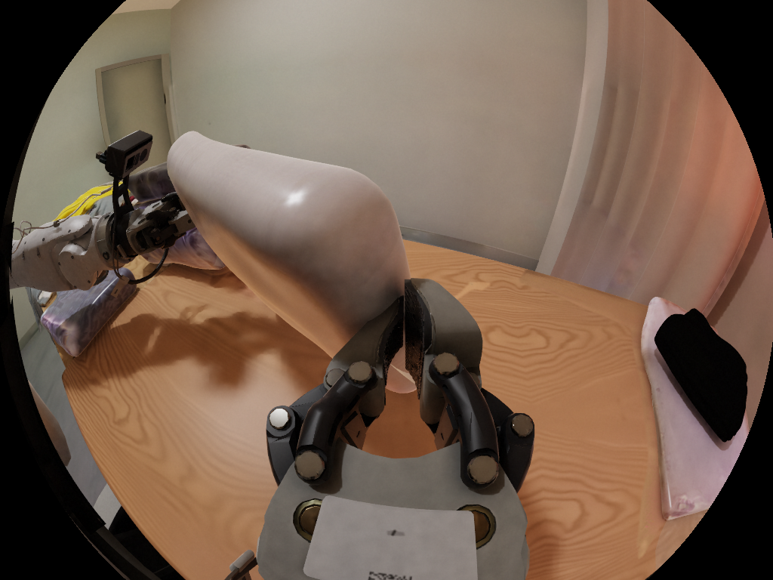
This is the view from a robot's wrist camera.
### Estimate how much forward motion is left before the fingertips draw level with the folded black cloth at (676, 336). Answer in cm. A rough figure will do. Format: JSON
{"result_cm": 4}

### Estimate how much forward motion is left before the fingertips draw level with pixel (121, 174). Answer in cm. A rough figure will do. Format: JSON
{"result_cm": 10}

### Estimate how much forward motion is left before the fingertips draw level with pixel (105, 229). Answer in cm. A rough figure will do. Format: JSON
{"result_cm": 8}

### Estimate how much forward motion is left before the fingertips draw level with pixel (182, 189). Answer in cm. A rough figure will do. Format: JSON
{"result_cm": 4}

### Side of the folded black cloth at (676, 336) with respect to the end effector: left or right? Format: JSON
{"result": "right"}

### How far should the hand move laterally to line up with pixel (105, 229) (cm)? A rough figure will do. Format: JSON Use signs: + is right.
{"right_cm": -37}

